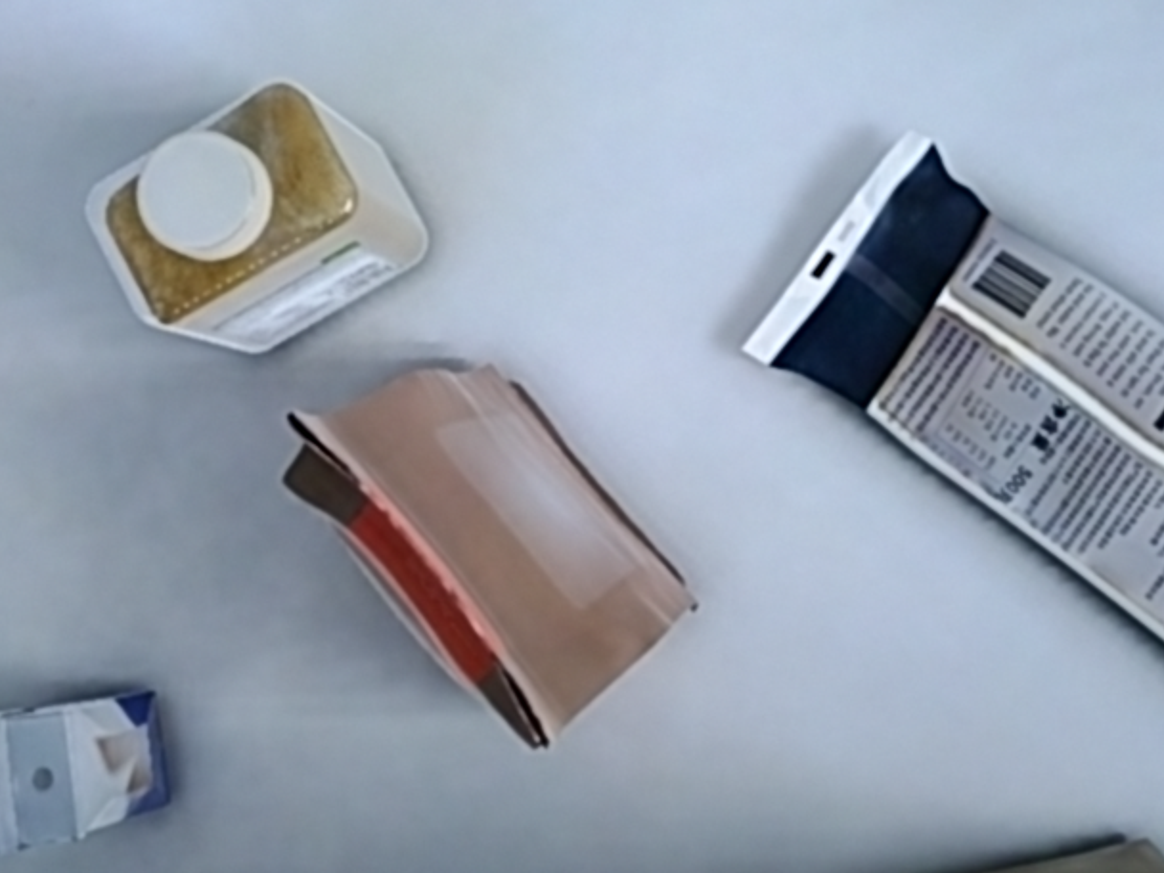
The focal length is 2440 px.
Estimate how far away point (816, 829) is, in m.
0.860
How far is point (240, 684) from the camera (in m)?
0.909
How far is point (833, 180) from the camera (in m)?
0.891
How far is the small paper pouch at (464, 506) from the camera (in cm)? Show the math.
True span ≈ 11.9 cm
Edge pixels: (368, 396), (616, 681)
Apparent span = √((616 - 368)² + (681 - 396)²) = 378 px
Distance from the camera = focal length · true span / apparent span = 2440 · 11.9 / 378 = 76.8 cm
